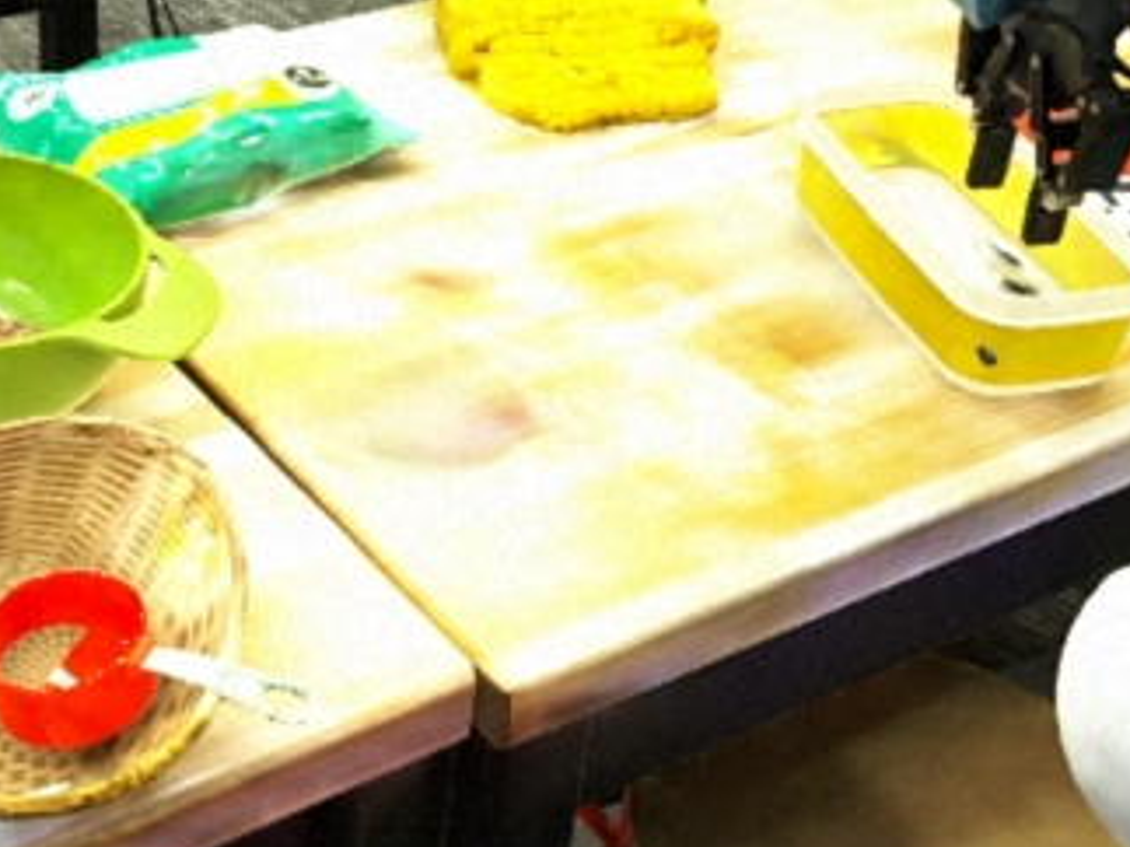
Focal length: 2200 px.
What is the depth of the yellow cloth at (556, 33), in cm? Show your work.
Actual size ≈ 18.3 cm
Edge pixels: (437, 42), (716, 21)
Size in pixels = √((716 − 437)² + (42 − 21)²) = 280 px
Depth = focal length × actual size ÷ size in pixels = 2200 × 18.3 ÷ 280 = 143.8 cm
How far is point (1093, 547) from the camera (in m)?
1.200
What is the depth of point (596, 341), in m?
1.193
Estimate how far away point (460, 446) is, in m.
1.108
